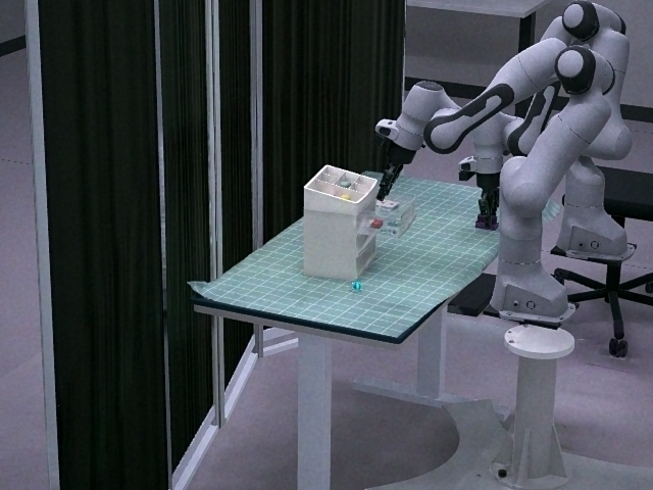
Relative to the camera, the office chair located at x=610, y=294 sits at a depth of 5.7 metres.
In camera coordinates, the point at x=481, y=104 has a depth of 3.9 metres.
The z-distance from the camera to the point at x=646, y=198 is 5.6 metres.
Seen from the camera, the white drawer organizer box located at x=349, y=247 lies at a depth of 4.2 metres.
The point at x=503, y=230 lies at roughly 4.0 metres from the camera.
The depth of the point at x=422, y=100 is 4.0 metres.
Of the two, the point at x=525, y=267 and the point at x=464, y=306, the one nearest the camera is the point at x=525, y=267.
